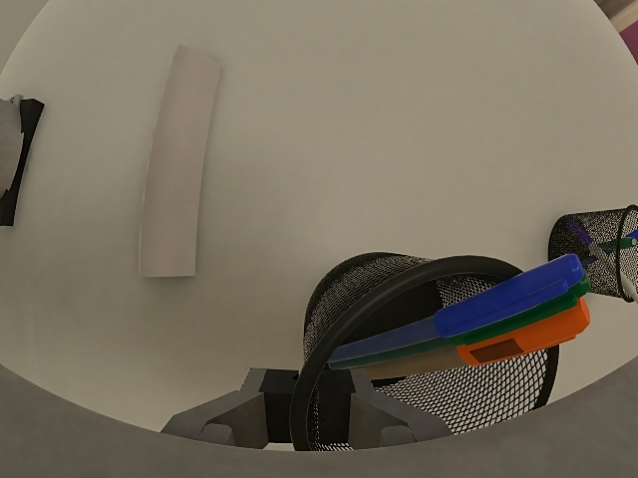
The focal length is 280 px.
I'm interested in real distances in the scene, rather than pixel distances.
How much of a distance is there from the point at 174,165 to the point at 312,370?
7.97 inches

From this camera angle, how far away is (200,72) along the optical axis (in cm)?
20.8

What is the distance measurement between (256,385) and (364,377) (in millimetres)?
29

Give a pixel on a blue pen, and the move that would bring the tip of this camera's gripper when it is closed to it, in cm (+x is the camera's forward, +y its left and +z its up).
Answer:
(468, 311), offset (-1.2, -4.6, 2.7)

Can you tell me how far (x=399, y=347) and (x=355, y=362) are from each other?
3.8 cm

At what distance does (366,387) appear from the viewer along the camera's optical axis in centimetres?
6.5

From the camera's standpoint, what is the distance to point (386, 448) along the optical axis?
0.106 feet

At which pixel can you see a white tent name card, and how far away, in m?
(170,162), 0.198 m

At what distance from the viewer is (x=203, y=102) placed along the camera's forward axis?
216mm

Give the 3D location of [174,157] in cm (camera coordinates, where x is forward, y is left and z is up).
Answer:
(20.1, 11.6, 6.6)

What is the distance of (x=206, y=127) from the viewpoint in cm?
22.3

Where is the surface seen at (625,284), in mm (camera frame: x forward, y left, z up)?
(143, -279, -41)

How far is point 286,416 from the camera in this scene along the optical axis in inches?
2.48

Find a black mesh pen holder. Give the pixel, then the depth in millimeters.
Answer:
[552,252], 230 millimeters

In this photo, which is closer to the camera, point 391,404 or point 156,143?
point 391,404

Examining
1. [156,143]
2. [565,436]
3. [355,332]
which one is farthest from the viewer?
[156,143]

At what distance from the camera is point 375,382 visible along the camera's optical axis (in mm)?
157

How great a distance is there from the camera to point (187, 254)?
217mm

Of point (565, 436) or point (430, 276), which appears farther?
point (430, 276)
